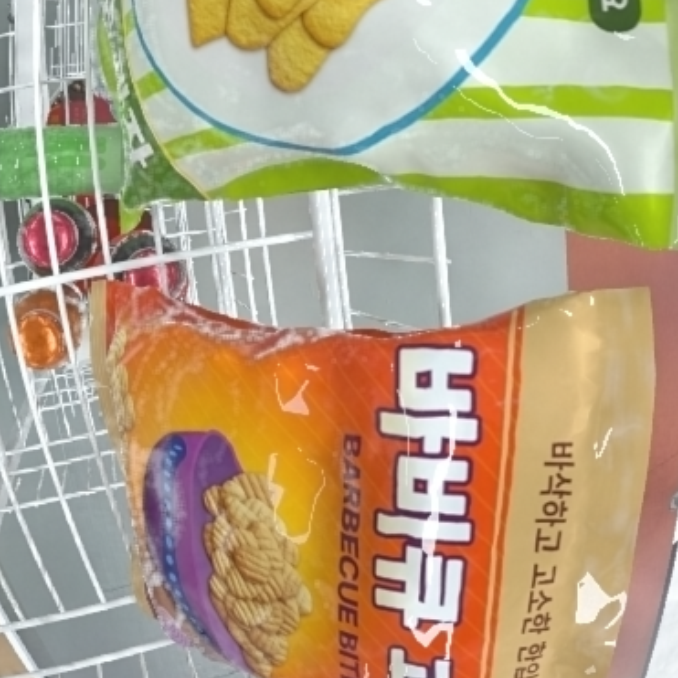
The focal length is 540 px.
What's the z-distance of the snack rack @ (331, 265) from the camera? I need it in centimetres. Answer: 25.2 centimetres
How far into the scene is the snack bag @ (476, 507), counting from the camera? I need it in centimetres. Answer: 12.5 centimetres
Who's closer to the camera, the spot at pixel (609, 234) or the spot at pixel (95, 103)? Answer: the spot at pixel (609, 234)
If I'm looking through this camera, how far away is the spot at pixel (560, 57)? I need it in centimetres. Answer: 9.2 centimetres
How much distance separates the camera from the spot at pixel (243, 116)? I need it in centimetres. Answer: 13.1 centimetres
